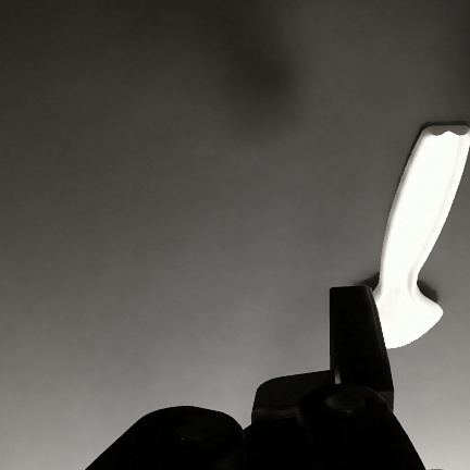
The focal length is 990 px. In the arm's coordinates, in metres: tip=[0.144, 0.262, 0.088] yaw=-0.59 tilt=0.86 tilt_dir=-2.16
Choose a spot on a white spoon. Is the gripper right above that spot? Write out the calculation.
White spoon: at (400, 251)
Where the gripper would land: (445, 121)
Offset right in the picture: about -0.001 m
Offset up in the picture: about -0.070 m
Picture right, in the arm's axes = (cos(yaw), sin(yaw)) = (cos(-0.59), sin(-0.59)) = (0.831, -0.556)
Picture up, in the arm's axes = (-sin(yaw), cos(yaw)) = (0.556, 0.831)
Move = offset right * picture right + offset up * picture up = -0.001 * (0.831, -0.556) + (-0.070) * (0.556, 0.831) = (-0.040, -0.058) m
Target = tip + move = (0.144, 0.262) + (-0.040, -0.058) = (0.104, 0.204) m
Distance to move = sqrt((-0.040)^2 + (-0.058)^2) = 0.070 m
Lined up (within 0.02 m)? 0.070 >= 0.02, so no
